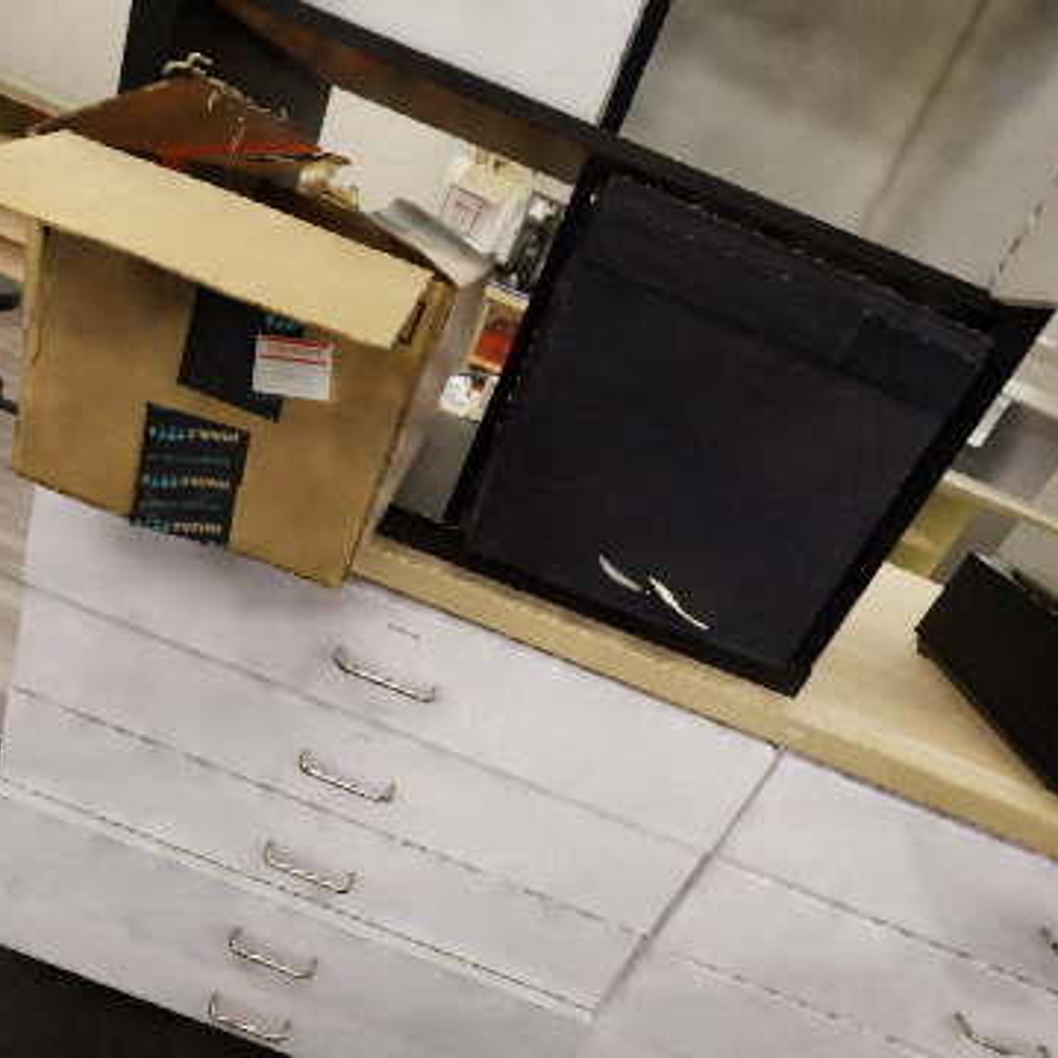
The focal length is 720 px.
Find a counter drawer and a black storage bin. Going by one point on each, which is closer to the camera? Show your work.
Counter drawer: pixel (518, 824), depth ≈ 77.4 cm
Black storage bin: pixel (615, 445), depth ≈ 60.6 cm
Depths: 60.6 < 77.4
Closer to the camera: black storage bin
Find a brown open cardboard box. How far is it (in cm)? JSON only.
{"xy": [224, 289], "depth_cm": 33.8}
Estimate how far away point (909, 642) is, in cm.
106.0
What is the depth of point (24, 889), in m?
0.905
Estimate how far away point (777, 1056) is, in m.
0.844
